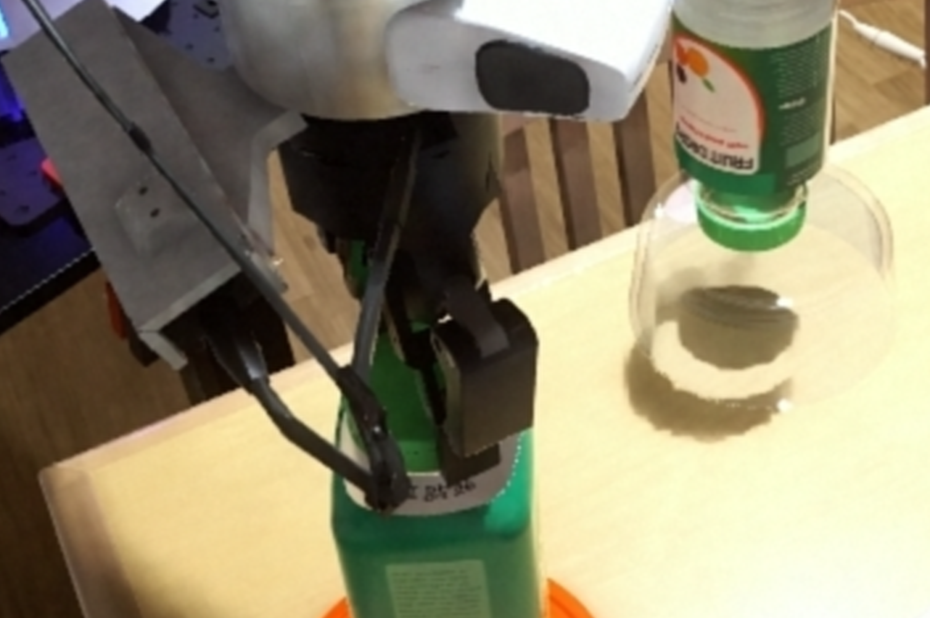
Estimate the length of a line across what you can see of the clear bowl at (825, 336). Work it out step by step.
Real size ≈ 14.4 cm
Opposite edges: (629, 297), (897, 278)
Size in the image = √((897 − 629)² + (297 − 278)²) = 269 px
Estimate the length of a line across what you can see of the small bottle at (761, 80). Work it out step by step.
Real size ≈ 7.7 cm
Opposite edges: (674, 80), (834, 80)
Size in the image = 834 − 674 = 160 px
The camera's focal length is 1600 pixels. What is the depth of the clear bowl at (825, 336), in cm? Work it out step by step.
Distance from the camera = focal length × real size ÷ size in the image = 1600 × 14.4 ÷ 269 = 85.7 cm
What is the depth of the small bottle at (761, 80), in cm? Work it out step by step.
Distance from the camera = focal length × real size ÷ size in the image = 1600 × 7.7 ÷ 160 = 77.0 cm
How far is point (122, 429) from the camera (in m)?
1.885
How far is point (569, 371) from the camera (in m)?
0.880
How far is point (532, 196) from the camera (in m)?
1.031
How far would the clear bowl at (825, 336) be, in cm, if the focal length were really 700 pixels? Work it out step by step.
Distance from the camera = focal length × real size ÷ size in the image = 700 × 14.4 ÷ 269 = 37.5 cm
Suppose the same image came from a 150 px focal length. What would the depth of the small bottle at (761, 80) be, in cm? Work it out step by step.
Distance from the camera = focal length × real size ÷ size in the image = 150 × 7.7 ÷ 160 = 7.2 cm
